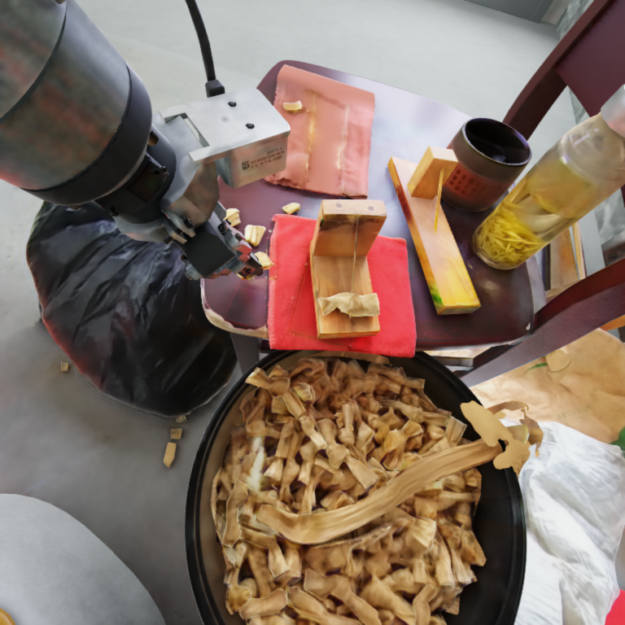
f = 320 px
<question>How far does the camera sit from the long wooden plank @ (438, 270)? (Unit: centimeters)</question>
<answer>~35.8 cm</answer>
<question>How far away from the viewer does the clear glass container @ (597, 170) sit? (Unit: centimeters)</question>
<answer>~27.0 cm</answer>
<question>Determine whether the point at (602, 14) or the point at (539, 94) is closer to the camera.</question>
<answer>the point at (602, 14)</answer>
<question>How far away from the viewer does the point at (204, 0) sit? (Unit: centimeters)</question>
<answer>~138.0 cm</answer>
